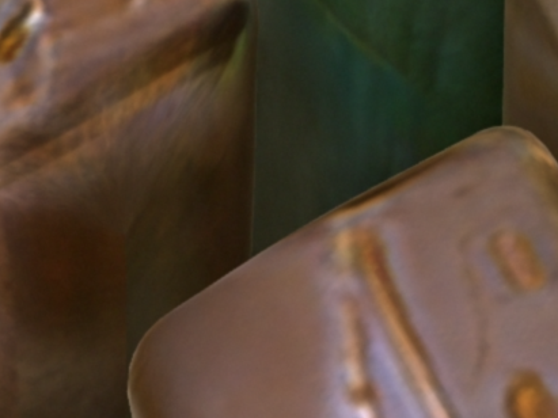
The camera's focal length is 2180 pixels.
Estimate the camera's range to the spot at pixel (182, 388).
(1) 0.19 metres
(2) 0.74 metres
(3) 0.30 metres
(4) 0.47 metres
-> (3) 0.30 metres
Between the spot at pixel (209, 391) and the spot at pixel (120, 53), what's closest to the camera?
(1) the spot at pixel (120, 53)
(2) the spot at pixel (209, 391)
-> (2) the spot at pixel (209, 391)
How long would a straight line from the spot at pixel (454, 239) to the spot at pixel (246, 296) be? A rough figure will do.
-> 0.03 metres
Verify: the spot at pixel (246, 296) has smaller depth from the camera than the spot at pixel (456, 91).
(1) No
(2) Yes
-> (2) Yes
